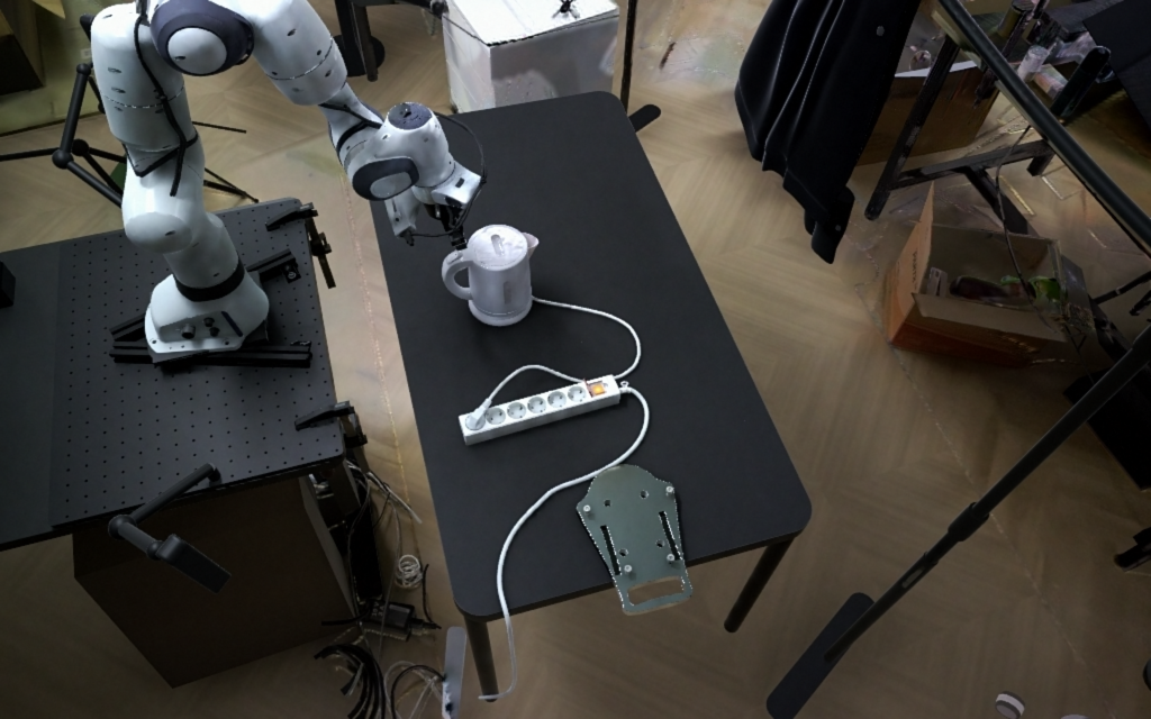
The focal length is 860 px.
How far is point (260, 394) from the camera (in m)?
1.585
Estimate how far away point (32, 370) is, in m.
1.622
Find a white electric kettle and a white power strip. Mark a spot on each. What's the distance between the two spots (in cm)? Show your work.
White electric kettle: pixel (498, 285), depth ≈ 175.1 cm
White power strip: pixel (522, 410), depth ≈ 171.2 cm
Difference in the image plane ≈ 25.6 cm
Depth difference = 175.1 - 171.2 = 3.9 cm
Straight-line distance = sqrt(difference in the image plane^2 + depth difference^2) = sqrt(25.6^2 + 3.9^2) = 25.9 cm
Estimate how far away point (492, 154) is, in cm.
215.3
